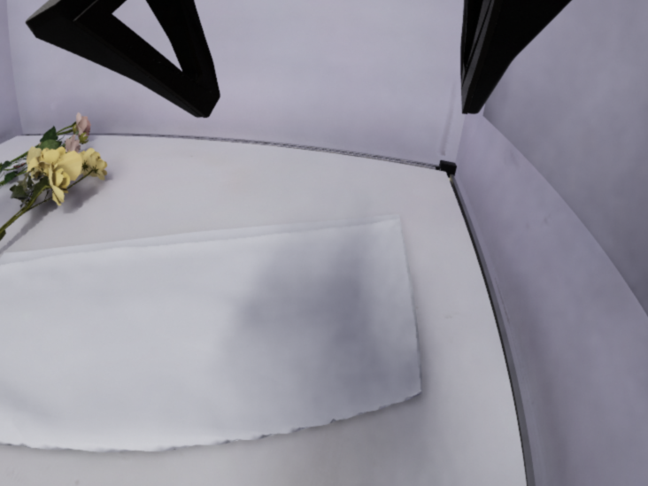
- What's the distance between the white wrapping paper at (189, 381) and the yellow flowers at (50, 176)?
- ~364 millimeters
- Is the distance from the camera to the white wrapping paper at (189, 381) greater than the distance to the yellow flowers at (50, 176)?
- no
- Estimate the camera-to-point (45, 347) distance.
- ~249 millimeters
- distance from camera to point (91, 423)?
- ~202 millimeters
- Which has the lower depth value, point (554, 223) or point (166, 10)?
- point (166, 10)
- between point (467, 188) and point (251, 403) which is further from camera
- point (467, 188)
